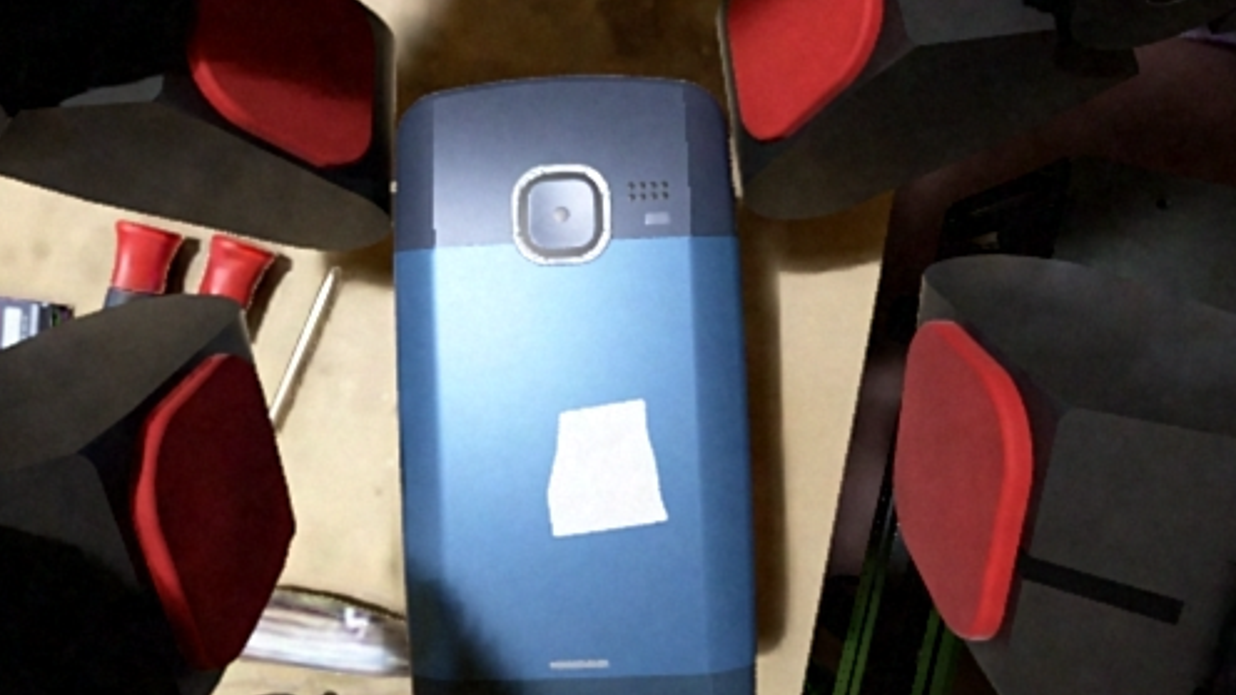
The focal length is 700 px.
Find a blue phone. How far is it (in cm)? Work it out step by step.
Pixel: (494, 170)
Opposite edges: (396, 170), (732, 170)
Apparent size = 732 - 396 = 336 px
Physical size ≈ 5.6 cm
Depth = focal length × physical size / apparent size = 700 × 5.6 / 336 = 11.7 cm
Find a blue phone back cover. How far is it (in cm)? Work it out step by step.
Pixel: (574, 429)
Opposite edges: (566, 266), (583, 677)
Apparent size = √((583 - 566)² + (677 - 266)²) = 411 px
Physical size ≈ 6.5 cm
Depth = focal length × physical size / apparent size = 700 × 6.5 / 411 = 11.1 cm
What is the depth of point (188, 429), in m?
0.079
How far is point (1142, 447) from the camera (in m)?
0.062
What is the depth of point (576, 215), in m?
0.114
